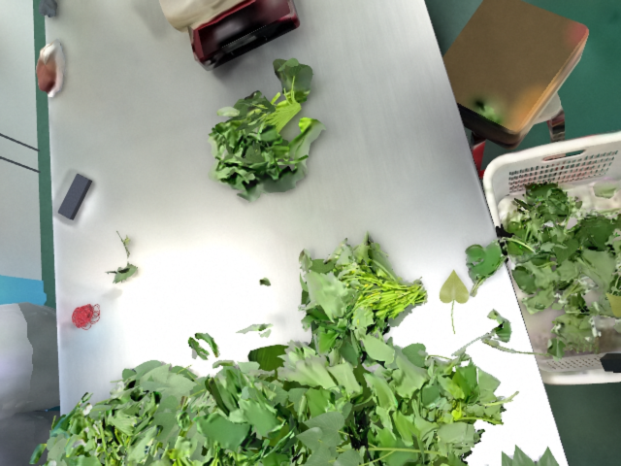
pixel (139, 233) depth value: 1402 millimetres
spatial distance pixel (392, 388) to pixel (240, 177): 664 millimetres
farther from lens, pixel (240, 177) or pixel (154, 411): pixel (240, 177)
range pixel (139, 233) to pixel (310, 438): 802 millimetres
sensor-to-pixel (392, 388) distance: 1011 millimetres
camera range to pixel (310, 438): 917 millimetres
